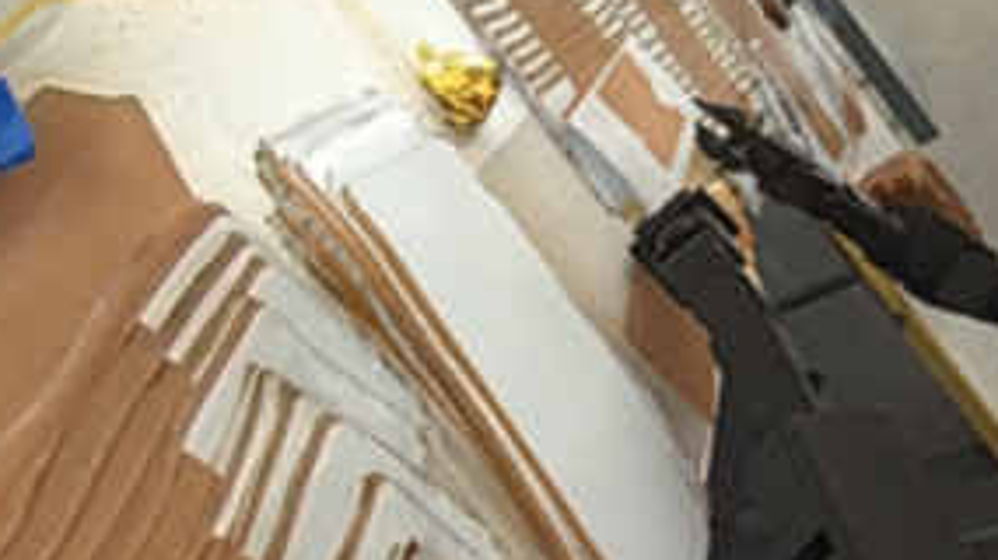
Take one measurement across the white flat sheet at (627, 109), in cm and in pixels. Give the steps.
True size ≈ 18.7 cm
Edges: (592, 70), (685, 175)
Apparent size = √((685 − 592)² + (175 − 70)²) = 140 px
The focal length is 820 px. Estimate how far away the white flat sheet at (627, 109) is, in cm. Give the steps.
Depth = focal length × true size ÷ apparent size = 820 × 18.7 ÷ 140 = 109.5 cm
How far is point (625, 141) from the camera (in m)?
0.996
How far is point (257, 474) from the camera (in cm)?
45.6
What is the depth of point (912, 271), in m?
1.197
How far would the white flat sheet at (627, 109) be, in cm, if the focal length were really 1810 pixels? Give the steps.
Depth = focal length × true size ÷ apparent size = 1810 × 18.7 ÷ 140 = 241.8 cm
